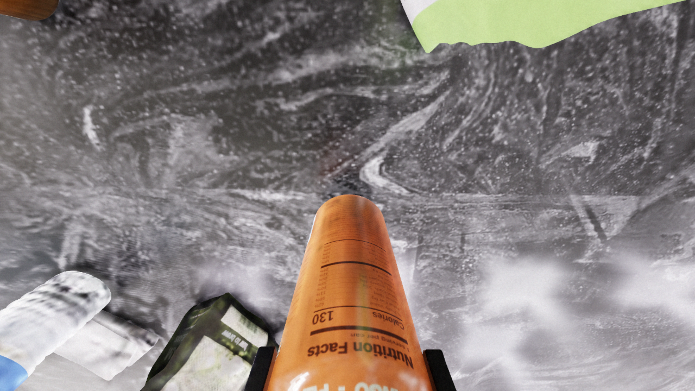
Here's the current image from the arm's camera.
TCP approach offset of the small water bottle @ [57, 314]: 0.097 m
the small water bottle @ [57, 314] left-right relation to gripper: left
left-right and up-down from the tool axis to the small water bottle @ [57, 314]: left by 0.310 m; down by 0.104 m
